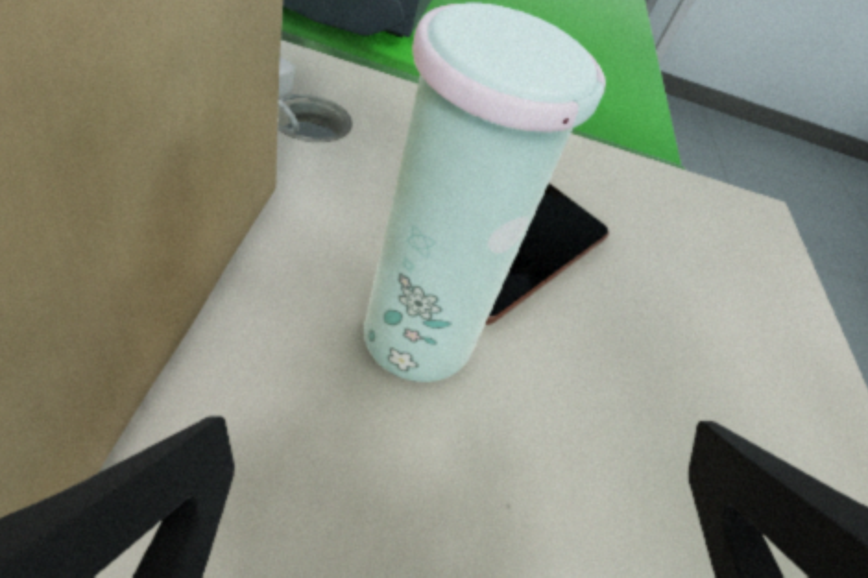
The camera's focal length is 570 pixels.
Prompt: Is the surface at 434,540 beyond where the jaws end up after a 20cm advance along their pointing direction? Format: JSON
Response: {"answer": false}

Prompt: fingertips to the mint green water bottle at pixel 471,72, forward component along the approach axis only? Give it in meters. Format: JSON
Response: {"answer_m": 0.129}

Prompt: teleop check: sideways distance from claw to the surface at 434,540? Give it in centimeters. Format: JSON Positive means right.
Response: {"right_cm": -1.4}

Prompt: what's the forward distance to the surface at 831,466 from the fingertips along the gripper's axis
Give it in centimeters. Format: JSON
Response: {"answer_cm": 21.4}

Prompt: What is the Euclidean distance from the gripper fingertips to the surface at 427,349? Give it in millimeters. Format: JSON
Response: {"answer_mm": 207}

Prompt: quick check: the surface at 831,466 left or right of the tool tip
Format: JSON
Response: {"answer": "right"}

